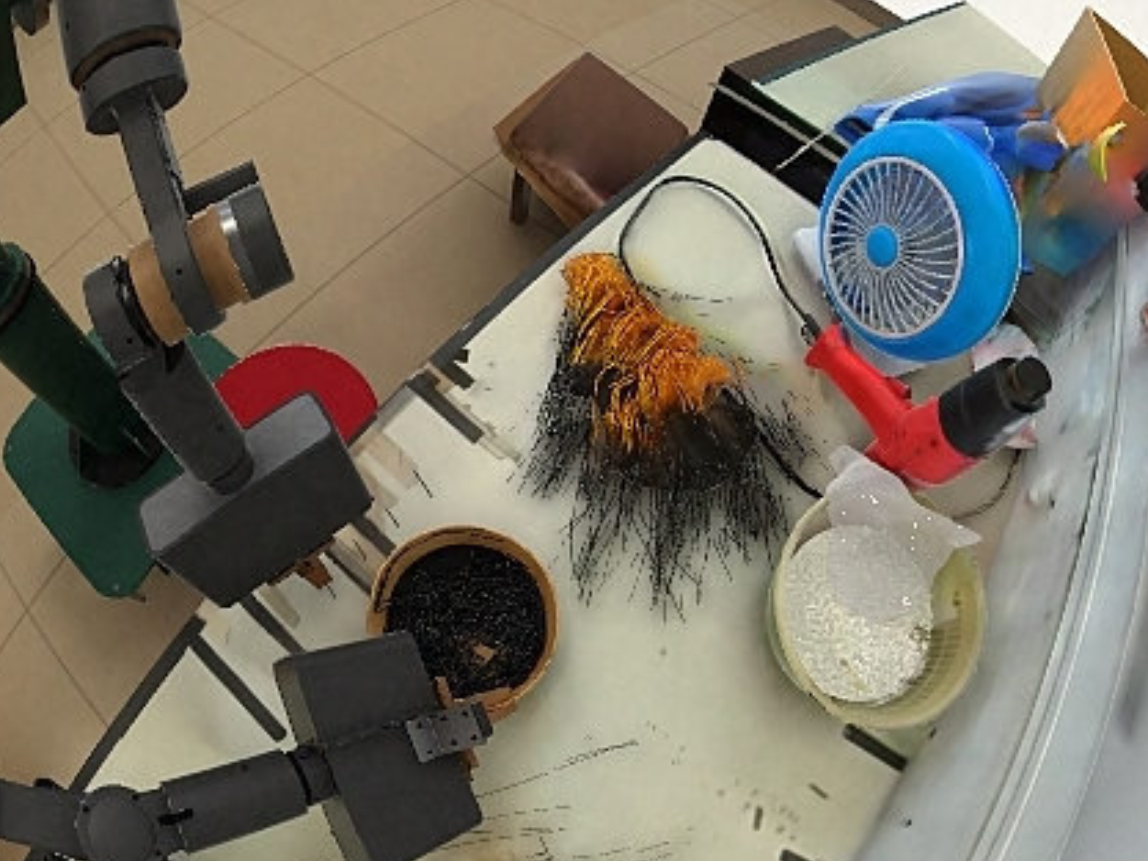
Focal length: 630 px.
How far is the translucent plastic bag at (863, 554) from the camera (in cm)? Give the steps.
Actual size ≈ 10.9 cm
Edges: (834, 597), (908, 492)
Apparent size = √((908 - 834)² + (597 - 492)²) = 128 px
Depth = focal length · actual size / apparent size = 630 · 10.9 / 128 = 53.6 cm
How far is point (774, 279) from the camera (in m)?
0.71
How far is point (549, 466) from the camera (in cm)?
55.1
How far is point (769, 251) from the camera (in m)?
0.72
